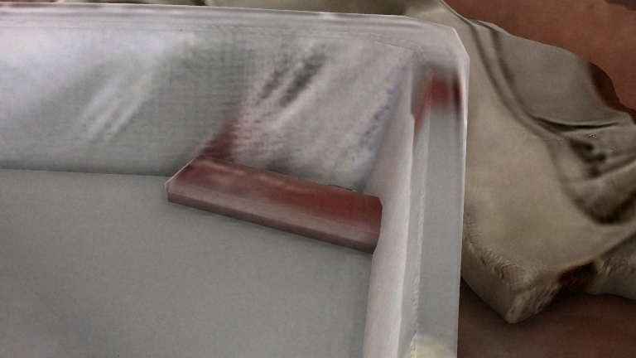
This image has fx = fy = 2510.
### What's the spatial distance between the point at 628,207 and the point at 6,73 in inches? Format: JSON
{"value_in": 5.9}

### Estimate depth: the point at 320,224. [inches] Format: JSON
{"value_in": 23.0}

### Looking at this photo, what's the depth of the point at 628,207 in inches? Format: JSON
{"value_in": 23.3}

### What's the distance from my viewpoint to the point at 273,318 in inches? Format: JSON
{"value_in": 22.4}

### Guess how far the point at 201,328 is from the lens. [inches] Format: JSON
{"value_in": 22.3}

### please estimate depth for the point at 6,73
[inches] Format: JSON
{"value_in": 23.5}

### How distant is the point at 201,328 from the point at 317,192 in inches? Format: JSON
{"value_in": 1.9}

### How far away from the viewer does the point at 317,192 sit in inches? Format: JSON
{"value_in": 23.3}

